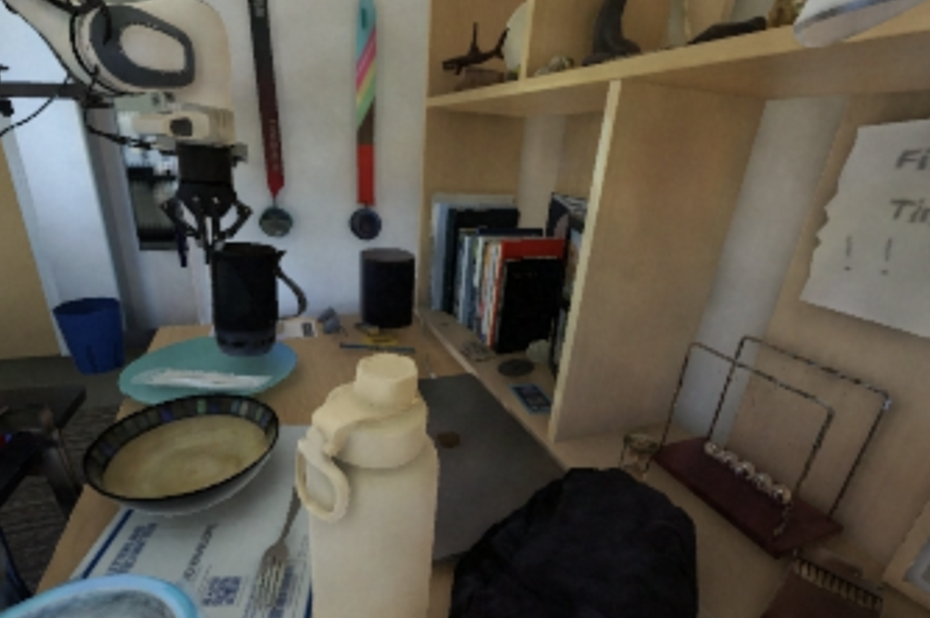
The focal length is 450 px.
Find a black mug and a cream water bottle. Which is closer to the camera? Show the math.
Black mug: at (235, 304), depth ≈ 71.9 cm
Cream water bottle: at (352, 572), depth ≈ 29.3 cm
Compare the depths: 29.3 < 71.9
Closer: cream water bottle
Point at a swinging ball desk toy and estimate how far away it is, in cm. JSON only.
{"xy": [772, 508], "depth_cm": 52.0}
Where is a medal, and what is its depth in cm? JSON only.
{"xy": [366, 76], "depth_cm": 103.8}
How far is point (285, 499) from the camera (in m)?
0.524
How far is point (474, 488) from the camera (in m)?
0.540
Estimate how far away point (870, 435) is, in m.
0.461
